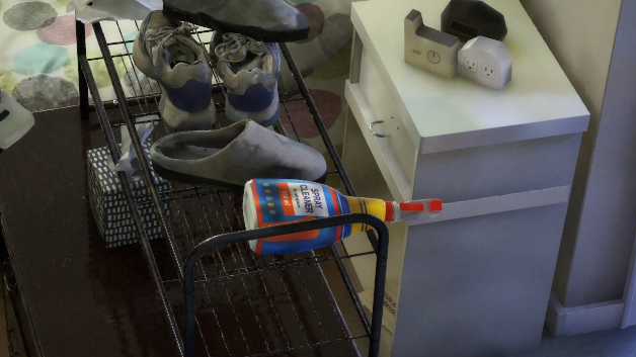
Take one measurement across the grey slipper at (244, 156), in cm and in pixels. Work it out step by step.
True size ≈ 23.5 cm
Edges: (155, 170), (310, 147)
Size in the image = sqrt((310 - 155)^2 + (170 - 147)^2) = 157 px
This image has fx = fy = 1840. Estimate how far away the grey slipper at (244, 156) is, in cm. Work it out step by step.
Distance from the camera = focal length * true size / size in the image = 1840 * 23.5 / 157 = 275.4 cm
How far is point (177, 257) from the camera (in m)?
2.616
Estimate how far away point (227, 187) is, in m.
2.730
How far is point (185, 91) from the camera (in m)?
2.795
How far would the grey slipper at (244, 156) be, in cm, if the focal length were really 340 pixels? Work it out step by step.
Distance from the camera = focal length * true size / size in the image = 340 * 23.5 / 157 = 50.9 cm
